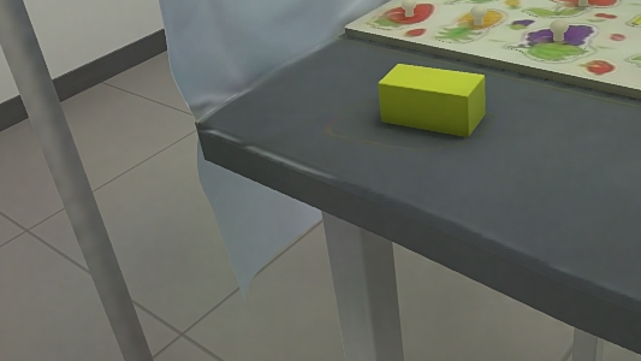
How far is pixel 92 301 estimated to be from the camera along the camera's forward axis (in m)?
1.472

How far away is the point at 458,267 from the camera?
347mm

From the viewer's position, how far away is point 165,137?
2024 millimetres

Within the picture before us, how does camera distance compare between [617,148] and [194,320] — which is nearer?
[617,148]

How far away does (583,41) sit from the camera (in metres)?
0.480

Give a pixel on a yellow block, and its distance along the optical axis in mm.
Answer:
(417, 90), 409 mm

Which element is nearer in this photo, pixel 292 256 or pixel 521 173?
pixel 521 173

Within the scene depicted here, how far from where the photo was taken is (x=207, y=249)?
1565 millimetres

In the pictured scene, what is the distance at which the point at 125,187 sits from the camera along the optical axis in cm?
182.8

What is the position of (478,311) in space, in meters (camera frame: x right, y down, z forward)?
(0.290, 0.239, 1.308)

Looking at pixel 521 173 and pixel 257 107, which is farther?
pixel 257 107

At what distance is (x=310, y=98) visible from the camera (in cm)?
47.9

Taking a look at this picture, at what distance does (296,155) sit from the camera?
1.373ft

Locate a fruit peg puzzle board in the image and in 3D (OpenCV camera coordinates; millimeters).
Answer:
(591, 67), at (173, -72, 447)

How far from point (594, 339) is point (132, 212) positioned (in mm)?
1106

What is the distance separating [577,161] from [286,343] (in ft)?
3.273

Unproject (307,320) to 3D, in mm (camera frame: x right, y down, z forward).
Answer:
(-25, 264, 1345)

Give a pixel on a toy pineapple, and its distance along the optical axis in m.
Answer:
(464,33), 0.519 m

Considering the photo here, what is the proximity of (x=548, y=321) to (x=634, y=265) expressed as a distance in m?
1.018

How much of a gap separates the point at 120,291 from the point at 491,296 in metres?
0.923
